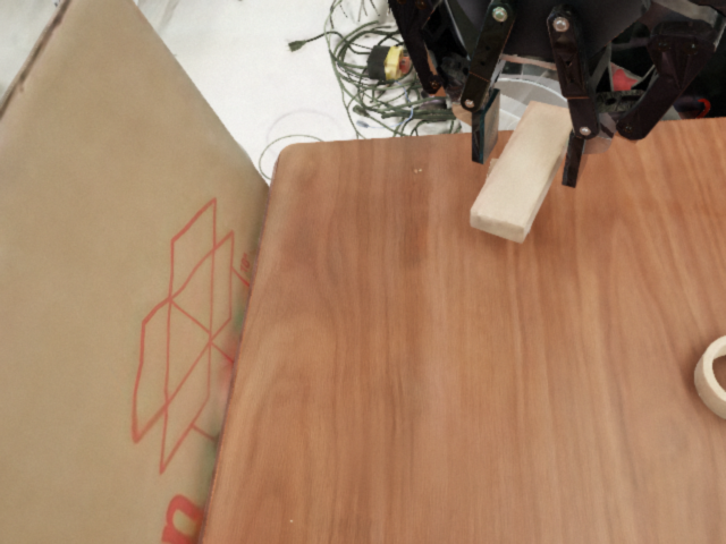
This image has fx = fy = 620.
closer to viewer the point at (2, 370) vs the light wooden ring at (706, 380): The point at (2, 370).
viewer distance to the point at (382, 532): 0.285 m.
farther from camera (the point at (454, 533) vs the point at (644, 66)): The point at (644, 66).
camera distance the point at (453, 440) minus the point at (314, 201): -0.101 m.
